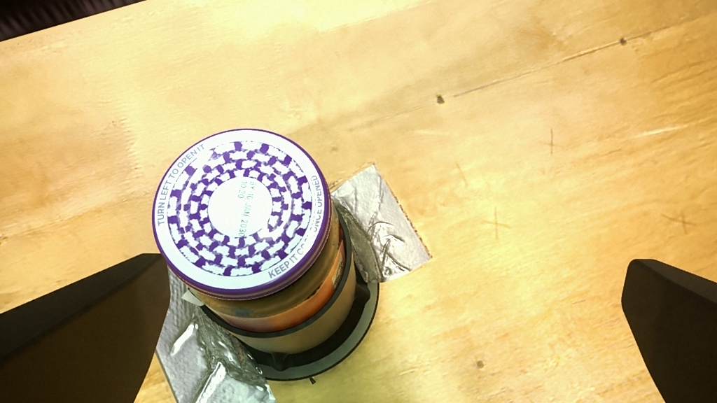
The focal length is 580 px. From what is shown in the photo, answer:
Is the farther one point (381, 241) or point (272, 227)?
point (381, 241)

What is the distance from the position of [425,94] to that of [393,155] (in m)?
0.050

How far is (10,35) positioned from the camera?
0.708m

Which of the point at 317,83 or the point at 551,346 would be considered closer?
the point at 551,346

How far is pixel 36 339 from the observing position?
7.1 centimetres

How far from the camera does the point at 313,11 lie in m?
0.410

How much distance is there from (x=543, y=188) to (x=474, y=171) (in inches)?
1.72

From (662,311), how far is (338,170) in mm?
278

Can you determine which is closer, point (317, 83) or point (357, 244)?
point (357, 244)

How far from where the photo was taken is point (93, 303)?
3.23 inches

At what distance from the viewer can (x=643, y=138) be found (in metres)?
0.369

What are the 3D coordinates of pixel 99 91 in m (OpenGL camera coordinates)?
(-0.175, 0.074, -0.389)

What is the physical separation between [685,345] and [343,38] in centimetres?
34.5

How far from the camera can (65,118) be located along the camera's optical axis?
382mm

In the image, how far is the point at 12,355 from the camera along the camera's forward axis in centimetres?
6.6

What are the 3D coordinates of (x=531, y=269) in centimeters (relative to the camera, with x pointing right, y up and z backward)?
(10.2, -4.0, -33.9)

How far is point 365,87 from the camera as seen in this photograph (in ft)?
1.269
